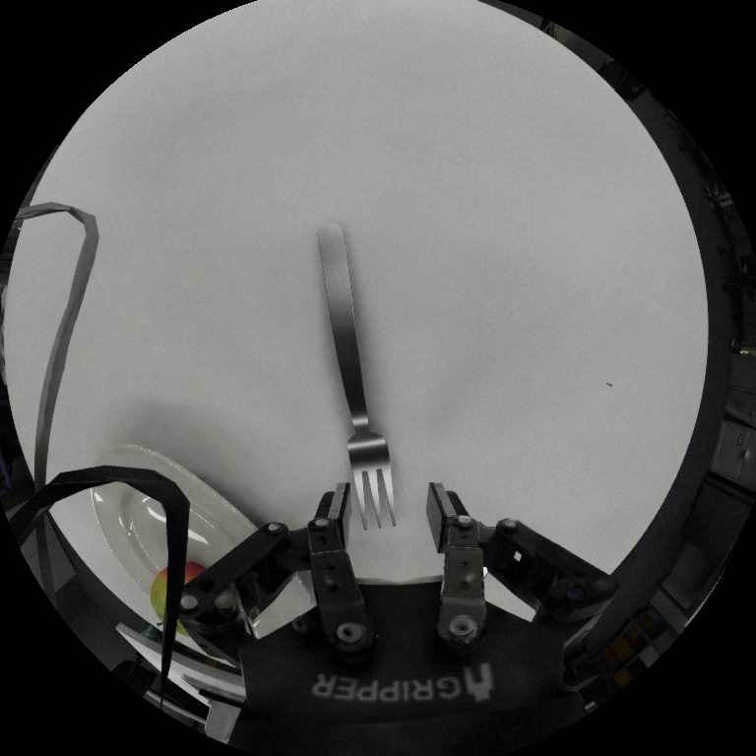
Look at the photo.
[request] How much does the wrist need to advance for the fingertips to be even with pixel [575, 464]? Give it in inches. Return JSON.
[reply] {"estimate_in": 1}
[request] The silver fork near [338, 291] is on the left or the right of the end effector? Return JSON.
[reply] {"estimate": "left"}
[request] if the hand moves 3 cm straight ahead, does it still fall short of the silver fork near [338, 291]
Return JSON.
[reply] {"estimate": false}
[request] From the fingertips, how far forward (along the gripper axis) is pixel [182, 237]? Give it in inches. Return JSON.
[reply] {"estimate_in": 1}
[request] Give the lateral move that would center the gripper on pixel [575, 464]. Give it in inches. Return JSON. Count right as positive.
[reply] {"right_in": 6}
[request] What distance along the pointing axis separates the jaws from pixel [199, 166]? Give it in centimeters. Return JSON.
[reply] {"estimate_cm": 2}
